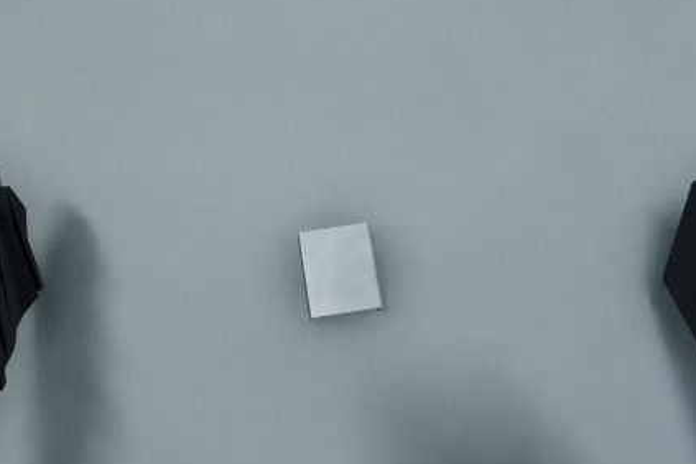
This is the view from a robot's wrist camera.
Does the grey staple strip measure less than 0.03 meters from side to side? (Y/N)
Y

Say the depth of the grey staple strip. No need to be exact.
0.13 meters

